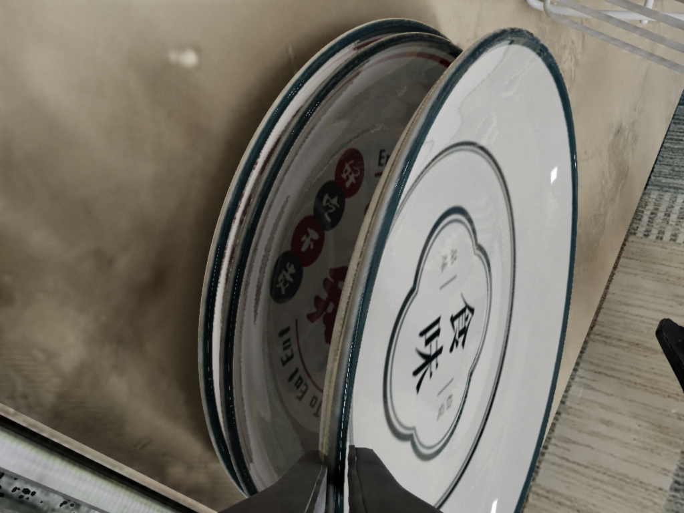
Along where the gripper points, the separation between its tips and the white dish rack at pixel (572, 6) is 19.7 cm.
Aiming the end effector at the white dish rack requires, in the camera image, a move up.
The arm's lateral step to align the jaws with the white dish rack is 10.8 cm right.
